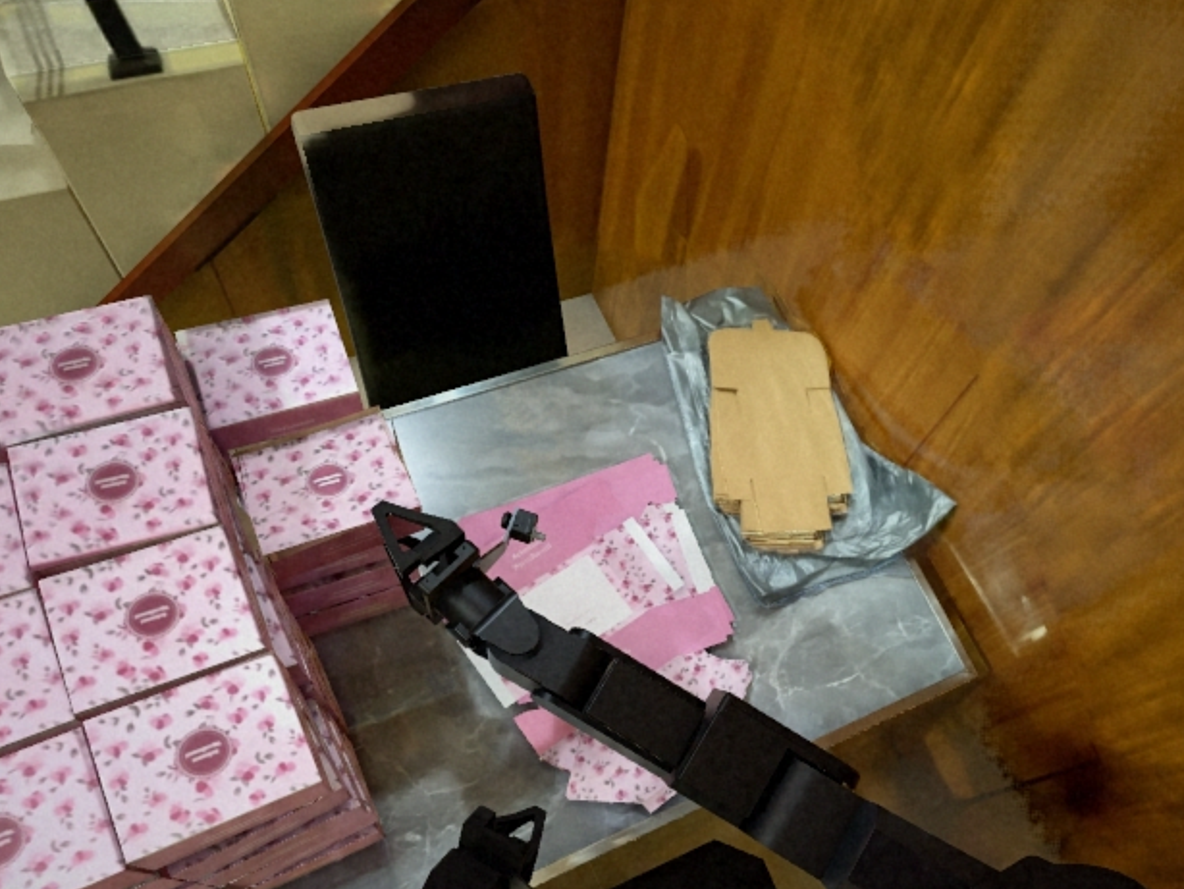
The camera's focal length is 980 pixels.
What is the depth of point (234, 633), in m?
0.795
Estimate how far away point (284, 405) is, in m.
0.950
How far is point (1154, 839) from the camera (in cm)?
116.8
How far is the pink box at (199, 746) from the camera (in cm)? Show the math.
Physical size ≈ 12.6 cm
Endpoints: (177, 686), (233, 835)
Size in the image = √((233 - 177)² + (835 - 686)²) = 159 px
Depth = focal length · physical size / size in the image = 980 · 12.6 / 159 = 77.7 cm
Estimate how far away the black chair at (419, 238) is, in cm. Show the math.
Physical size ≈ 30.3 cm
Endpoints: (331, 263), (547, 203)
Size in the image = √((547 - 331)² + (263 - 203)²) = 224 px
Depth = focal length · physical size / size in the image = 980 · 30.3 / 224 = 132.6 cm
